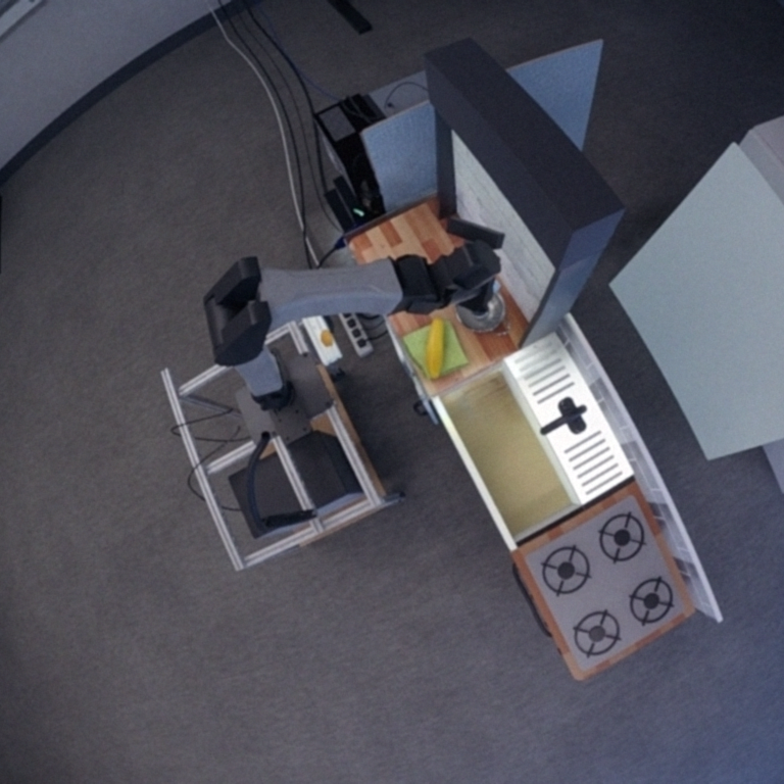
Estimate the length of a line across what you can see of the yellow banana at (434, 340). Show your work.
Physical size ≈ 11.3 cm
Edge pixels: (434, 319), (434, 377)
Size in the image = 377 - 319 = 58 px
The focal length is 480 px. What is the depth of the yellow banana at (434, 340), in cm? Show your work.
Distance from the camera = focal length · physical size / size in the image = 480 · 11.3 / 58 = 93.5 cm
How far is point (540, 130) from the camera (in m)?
0.49
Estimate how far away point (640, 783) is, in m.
1.09
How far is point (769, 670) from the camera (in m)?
1.10
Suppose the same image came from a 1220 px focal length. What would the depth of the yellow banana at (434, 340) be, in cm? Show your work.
Distance from the camera = focal length · physical size / size in the image = 1220 · 11.3 / 58 = 237.7 cm
